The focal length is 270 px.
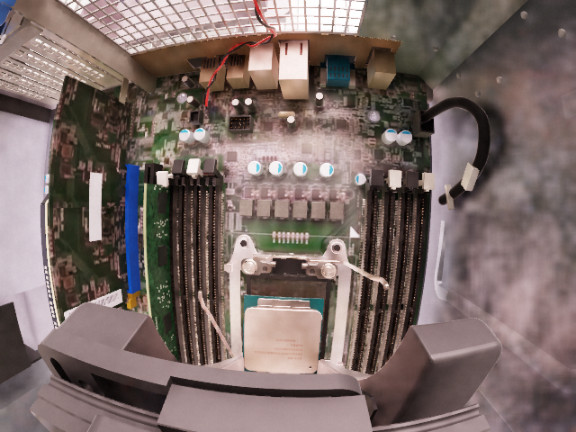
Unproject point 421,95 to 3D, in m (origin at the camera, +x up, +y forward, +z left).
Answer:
(0.078, 0.149, -0.087)

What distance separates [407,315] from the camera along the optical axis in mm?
150

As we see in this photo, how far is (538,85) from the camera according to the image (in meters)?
0.057

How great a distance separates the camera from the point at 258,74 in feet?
0.445

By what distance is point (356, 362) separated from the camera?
156 millimetres

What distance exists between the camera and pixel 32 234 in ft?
0.580

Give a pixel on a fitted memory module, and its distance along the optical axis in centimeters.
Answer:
(164, 324), 14.9 centimeters

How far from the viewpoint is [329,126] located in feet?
0.510

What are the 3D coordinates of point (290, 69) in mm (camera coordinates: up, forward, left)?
(77, 128, -1)

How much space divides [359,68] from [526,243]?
138 mm

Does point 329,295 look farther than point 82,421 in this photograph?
Yes

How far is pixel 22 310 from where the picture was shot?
0.192 meters

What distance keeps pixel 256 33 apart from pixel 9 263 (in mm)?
271

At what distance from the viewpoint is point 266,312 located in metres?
0.142

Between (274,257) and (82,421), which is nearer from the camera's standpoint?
(82,421)

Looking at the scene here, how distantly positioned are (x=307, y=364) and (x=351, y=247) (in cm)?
7.4

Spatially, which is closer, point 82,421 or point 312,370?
point 82,421

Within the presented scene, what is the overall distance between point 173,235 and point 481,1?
0.678 feet
